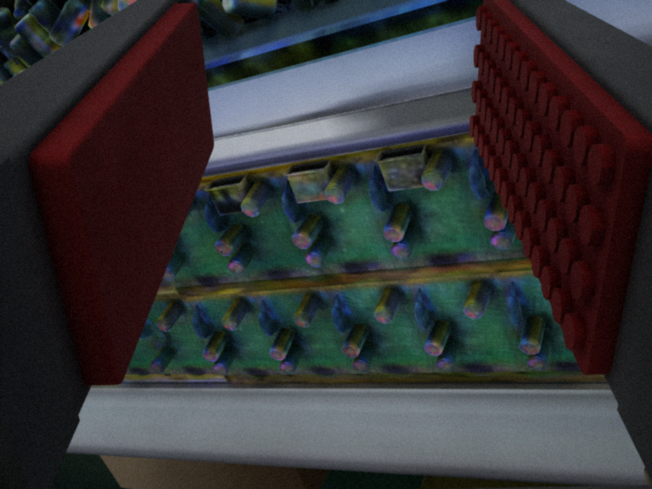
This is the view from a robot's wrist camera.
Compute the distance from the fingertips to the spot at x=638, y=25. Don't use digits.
Ninety-three millimetres.
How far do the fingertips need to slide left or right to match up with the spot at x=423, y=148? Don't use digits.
Right: twenty-five millimetres.
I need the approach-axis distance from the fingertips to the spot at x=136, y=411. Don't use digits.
One hundred fifty millimetres.
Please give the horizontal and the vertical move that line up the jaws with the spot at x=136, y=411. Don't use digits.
Left: ninety millimetres; down: two hundred millimetres.
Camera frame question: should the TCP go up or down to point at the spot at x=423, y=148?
Down.
